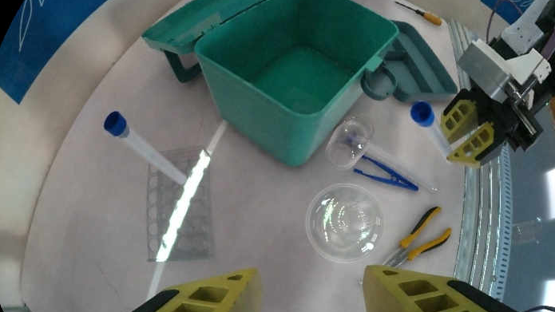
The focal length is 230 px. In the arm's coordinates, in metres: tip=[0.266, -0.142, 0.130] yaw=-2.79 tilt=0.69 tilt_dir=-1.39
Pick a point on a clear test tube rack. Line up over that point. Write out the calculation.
Clear test tube rack: pixel (194, 165)
Where the gripper would land: (288, 258)
Error right in the picture ~ -0.121 m
Error up in the picture ~ 0.111 m
Picture right, in the arm's axes = (cos(yaw), sin(yaw)) = (cos(-2.79), sin(-2.79)) = (-0.939, -0.344)
Picture up, in the arm's axes = (-sin(yaw), cos(yaw)) = (0.344, -0.939)
Move = error right * picture right + error up * picture up = -0.121 * (-0.939, -0.344) + 0.111 * (0.344, -0.939) = (0.152, -0.063) m
Goal = tip + move = (0.266, -0.142) + (0.152, -0.063) = (0.418, -0.205) m
Distance to move = sqrt(0.152**2 + (-0.063)**2) = 0.165 m
Lined up to begin with (within 0.02 m)? 0.165 >= 0.02, so no
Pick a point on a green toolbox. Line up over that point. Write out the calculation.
Green toolbox: pixel (305, 85)
Where the gripper would land: (288, 258)
Error right in the picture ~ 0.026 m
Error up in the picture ~ 0.247 m
Picture right, in the arm's axes = (cos(yaw), sin(yaw)) = (cos(-2.79), sin(-2.79)) = (-0.939, -0.344)
Picture up, in the arm's axes = (-sin(yaw), cos(yaw)) = (0.344, -0.939)
Move = error right * picture right + error up * picture up = 0.026 * (-0.939, -0.344) + 0.247 * (0.344, -0.939) = (0.061, -0.241) m
Goal = tip + move = (0.266, -0.142) + (0.061, -0.241) = (0.327, -0.383) m
Distance to move = sqrt(0.061**2 + (-0.241)**2) = 0.249 m
Lined up to begin with (within 0.02 m)? 0.249 >= 0.02, so no
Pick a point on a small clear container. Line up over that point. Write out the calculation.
Small clear container: pixel (350, 144)
Where the gripper would land: (288, 258)
Error right in the picture ~ 0.063 m
Error up in the picture ~ 0.117 m
Picture right, in the arm's axes = (cos(yaw), sin(yaw)) = (cos(-2.79), sin(-2.79)) = (-0.939, -0.344)
Picture up, in the arm's axes = (-sin(yaw), cos(yaw)) = (0.344, -0.939)
Move = error right * picture right + error up * picture up = 0.063 * (-0.939, -0.344) + 0.117 * (0.344, -0.939) = (-0.019, -0.132) m
Goal = tip + move = (0.266, -0.142) + (-0.019, -0.132) = (0.247, -0.274) m
Distance to move = sqrt((-0.019)**2 + (-0.132)**2) = 0.133 m
Lined up to begin with (within 0.02 m)? 0.133 >= 0.02, so no
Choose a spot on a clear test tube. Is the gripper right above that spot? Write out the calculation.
Clear test tube: pixel (430, 132)
Where the gripper would land: (288, 258)
Error right in the picture ~ 0.093 m
Error up in the picture ~ 0.085 m
Picture right, in the arm's axes = (cos(yaw), sin(yaw)) = (cos(-2.79), sin(-2.79)) = (-0.939, -0.344)
Picture up, in the arm's axes = (-sin(yaw), cos(yaw)) = (0.344, -0.939)
Move = error right * picture right + error up * picture up = 0.093 * (-0.939, -0.344) + 0.085 * (0.344, -0.939) = (-0.058, -0.112) m
Goal = tip + move = (0.266, -0.142) + (-0.058, -0.112) = (0.208, -0.254) m
Distance to move = sqrt((-0.058)**2 + (-0.112)**2) = 0.126 m
Lined up (within 0.02 m)? 0.126 >= 0.02, so no
